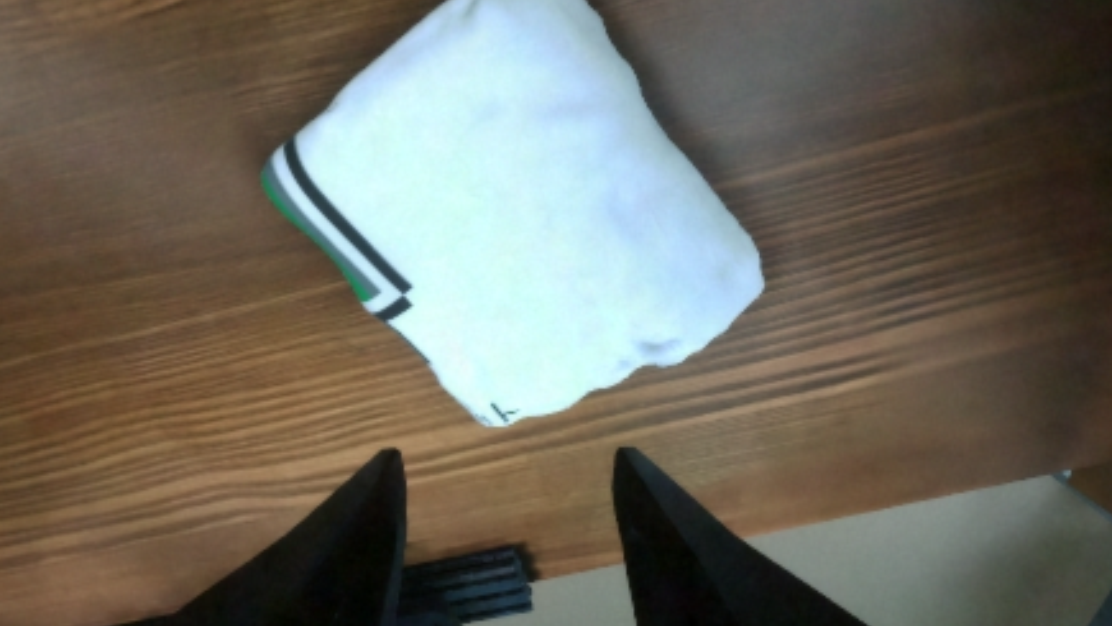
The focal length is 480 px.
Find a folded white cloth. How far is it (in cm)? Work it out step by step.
Pixel: (440, 203)
Endpoints: (386, 48), (643, 364)
Size in the image = sqrt((643 - 386)^2 + (364 - 48)^2) = 407 px
Actual size ≈ 17.1 cm
Depth = focal length * actual size / size in the image = 480 * 17.1 / 407 = 20.2 cm
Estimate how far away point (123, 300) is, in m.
0.248
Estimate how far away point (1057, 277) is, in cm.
26.4
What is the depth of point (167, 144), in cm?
21.0
